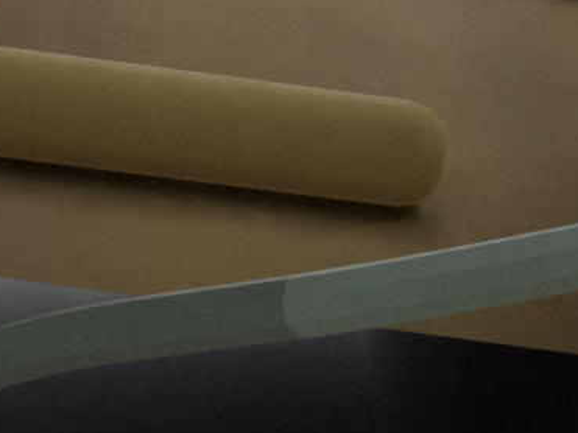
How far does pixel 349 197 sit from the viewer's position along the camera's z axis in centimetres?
40.1

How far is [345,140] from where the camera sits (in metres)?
0.396

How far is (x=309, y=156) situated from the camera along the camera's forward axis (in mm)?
396

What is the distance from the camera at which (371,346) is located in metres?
0.325

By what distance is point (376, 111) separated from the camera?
39.8 cm

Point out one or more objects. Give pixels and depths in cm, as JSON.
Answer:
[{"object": "beige rod", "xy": [147, 116], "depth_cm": 39.3}]

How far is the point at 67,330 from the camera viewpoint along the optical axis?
244mm

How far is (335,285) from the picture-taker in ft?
0.763

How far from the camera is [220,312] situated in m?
0.237
